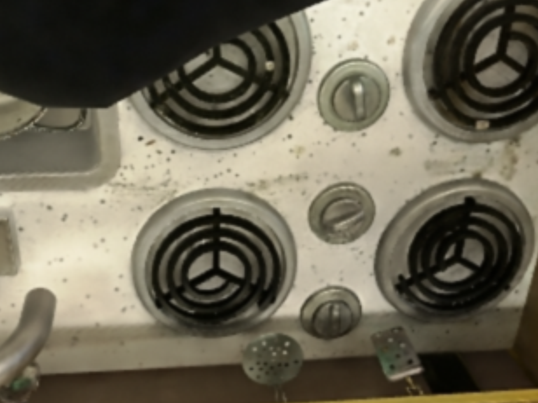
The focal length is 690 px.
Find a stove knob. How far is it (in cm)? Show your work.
Pixel: (360, 105)
Endpoints: (338, 115), (373, 81)
Span in pixels = √((373 - 338)² + (115 - 81)²) = 49 px
Real span ≈ 3.4 cm
Depth = focal length · real span / span in pixels = 690 · 3.4 / 49 = 47.9 cm
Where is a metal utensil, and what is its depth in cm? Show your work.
Pixel: (254, 355)
Endpoints: (243, 354), (296, 375)
Span in pixels = √((296 - 243)² + (375 - 354)²) = 57 px
Real span ≈ 4.5 cm
Depth = focal length · real span / span in pixels = 690 · 4.5 / 57 = 54.5 cm
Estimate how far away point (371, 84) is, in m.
0.492
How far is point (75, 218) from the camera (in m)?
0.531
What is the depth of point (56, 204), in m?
0.524
